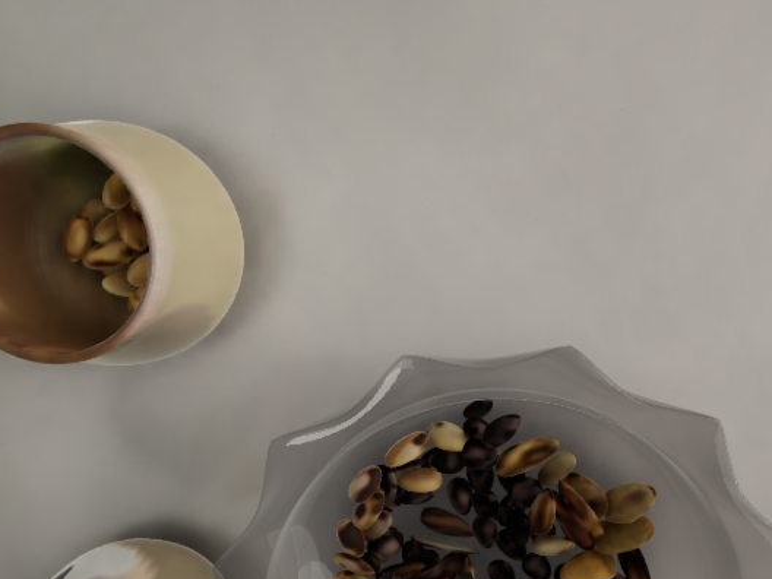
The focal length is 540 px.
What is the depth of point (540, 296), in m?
0.205
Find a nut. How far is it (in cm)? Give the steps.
Pixel: (84, 233)
Edges: (70, 260), (84, 216)
Span in the image = √((84 - 70)² + (260 - 216)²) = 46 px
Physical span ≈ 1.6 cm
Depth = focal length × physical span / span in the image = 540 × 1.6 / 46 = 18.8 cm
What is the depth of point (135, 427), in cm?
22.1
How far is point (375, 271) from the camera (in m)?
0.206
